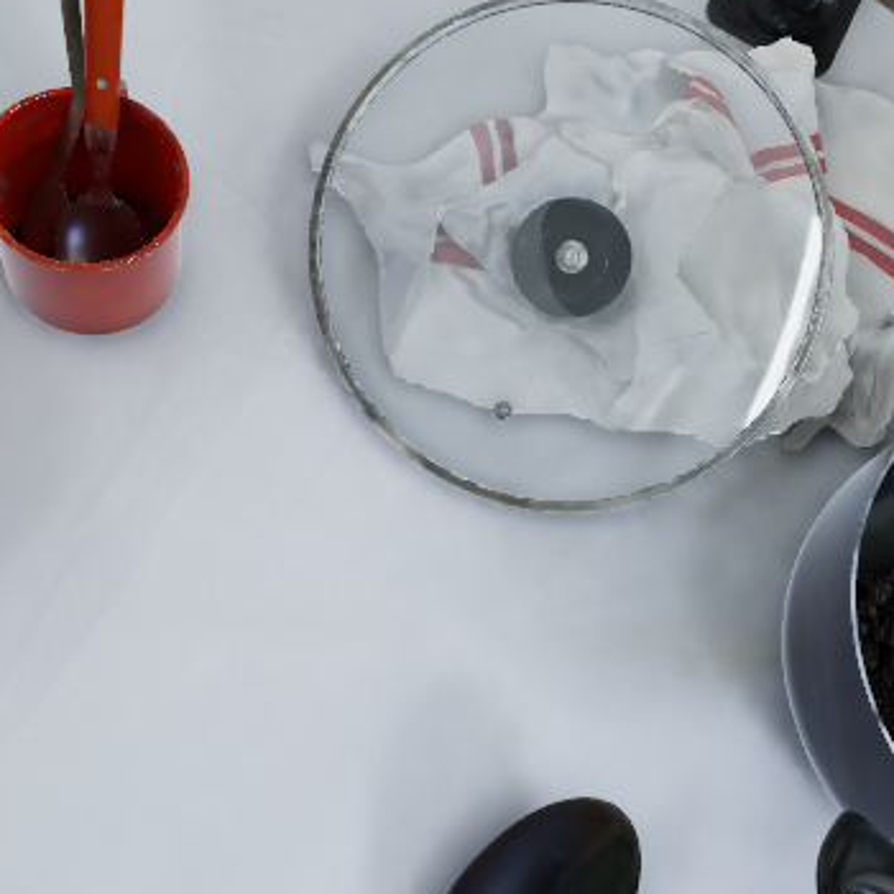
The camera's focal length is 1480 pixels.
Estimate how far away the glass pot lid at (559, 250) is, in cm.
70.5
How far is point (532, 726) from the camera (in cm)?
67.7
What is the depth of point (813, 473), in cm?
75.4
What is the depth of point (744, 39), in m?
0.83
